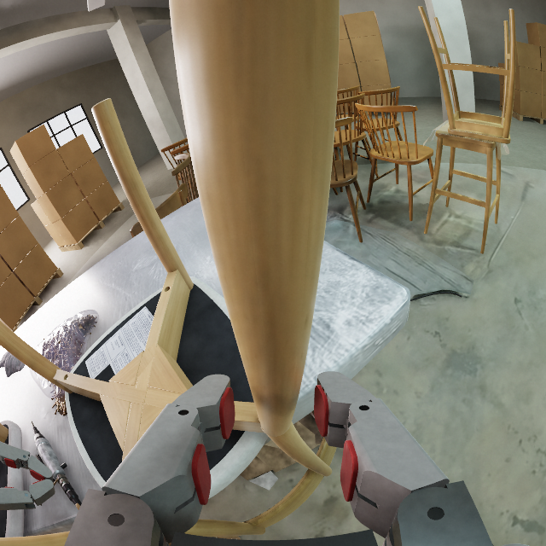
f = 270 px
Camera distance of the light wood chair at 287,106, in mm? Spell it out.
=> forty-four millimetres
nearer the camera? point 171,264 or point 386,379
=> point 171,264
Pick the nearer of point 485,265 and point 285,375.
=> point 285,375
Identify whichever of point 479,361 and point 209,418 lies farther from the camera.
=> point 479,361
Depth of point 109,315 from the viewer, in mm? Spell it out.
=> six hundred ninety-one millimetres
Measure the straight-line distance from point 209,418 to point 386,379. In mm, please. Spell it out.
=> one thousand one hundred nineteen millimetres
